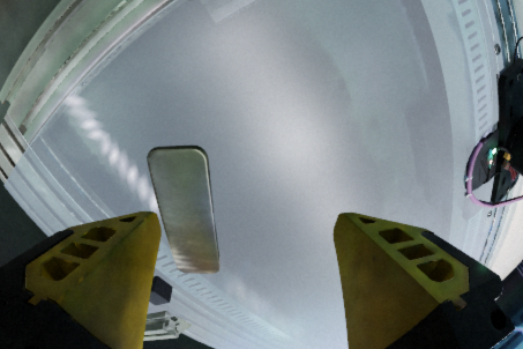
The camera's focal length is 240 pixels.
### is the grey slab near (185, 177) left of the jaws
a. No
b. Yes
b

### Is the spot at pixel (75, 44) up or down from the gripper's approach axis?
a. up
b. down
a

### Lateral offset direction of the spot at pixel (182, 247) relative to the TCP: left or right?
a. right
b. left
b

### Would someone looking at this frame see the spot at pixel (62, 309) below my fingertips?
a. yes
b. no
a

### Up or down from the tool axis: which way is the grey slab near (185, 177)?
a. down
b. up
a

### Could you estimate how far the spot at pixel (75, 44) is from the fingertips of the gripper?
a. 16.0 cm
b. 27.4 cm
a

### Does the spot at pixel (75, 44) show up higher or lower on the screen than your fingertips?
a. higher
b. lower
a

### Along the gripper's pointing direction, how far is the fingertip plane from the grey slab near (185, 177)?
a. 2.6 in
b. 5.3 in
a

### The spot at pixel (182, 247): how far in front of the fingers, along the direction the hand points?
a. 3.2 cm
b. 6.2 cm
b

